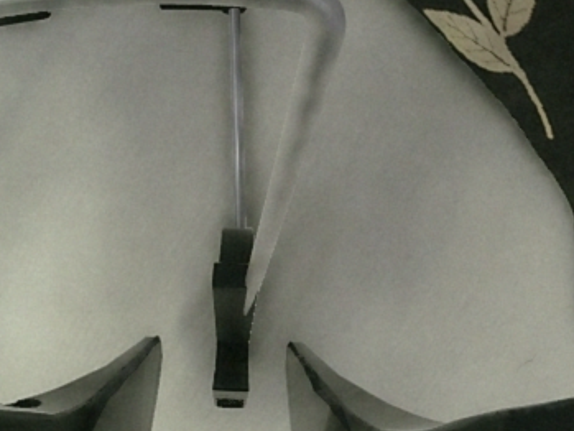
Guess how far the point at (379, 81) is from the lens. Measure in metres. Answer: 0.172 meters.
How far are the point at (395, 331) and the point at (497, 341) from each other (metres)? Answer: 0.068 meters.
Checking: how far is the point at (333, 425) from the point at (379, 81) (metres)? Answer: 0.144 meters.
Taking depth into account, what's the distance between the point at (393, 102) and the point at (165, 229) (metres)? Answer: 0.114 meters.
